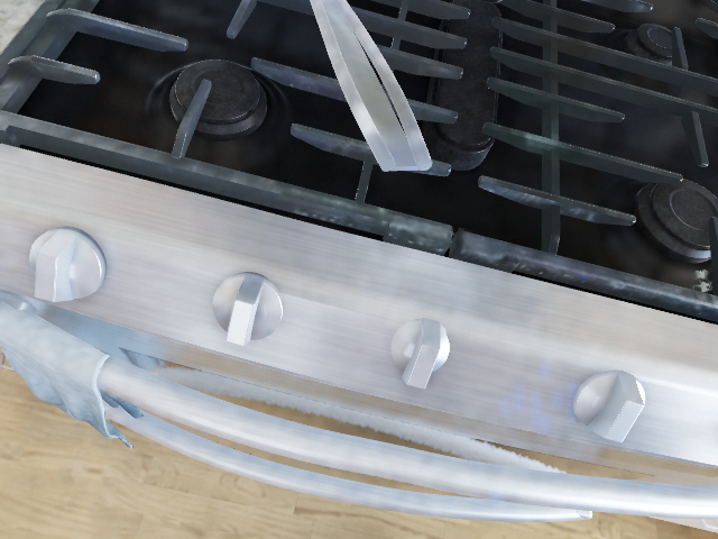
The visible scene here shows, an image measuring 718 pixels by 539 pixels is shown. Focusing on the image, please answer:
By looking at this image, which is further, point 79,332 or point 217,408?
point 79,332

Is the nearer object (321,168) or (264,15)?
(321,168)

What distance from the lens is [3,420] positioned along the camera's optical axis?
110.5cm

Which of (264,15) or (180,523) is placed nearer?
(264,15)

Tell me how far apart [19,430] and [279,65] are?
3.628ft

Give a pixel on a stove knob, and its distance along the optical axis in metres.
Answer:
(242, 317), 0.324 metres

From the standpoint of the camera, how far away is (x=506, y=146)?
0.50 meters

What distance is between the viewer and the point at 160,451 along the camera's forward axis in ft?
3.70

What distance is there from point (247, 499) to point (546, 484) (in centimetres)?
89.7

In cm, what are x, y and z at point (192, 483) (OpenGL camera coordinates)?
(-37.1, -47.6, -111.0)

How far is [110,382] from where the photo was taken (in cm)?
37.5

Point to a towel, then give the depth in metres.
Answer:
(68, 384), 0.399 metres

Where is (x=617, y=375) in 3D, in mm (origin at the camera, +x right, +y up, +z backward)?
(180, -74, -346)

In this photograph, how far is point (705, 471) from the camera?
0.44m

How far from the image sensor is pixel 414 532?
1138mm

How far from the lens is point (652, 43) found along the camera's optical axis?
56.4 cm

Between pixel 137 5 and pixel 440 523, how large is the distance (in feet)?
3.79

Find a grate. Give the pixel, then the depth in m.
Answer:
(681, 299), 0.381 m

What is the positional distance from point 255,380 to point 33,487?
929 millimetres

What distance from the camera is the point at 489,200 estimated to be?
46.1cm
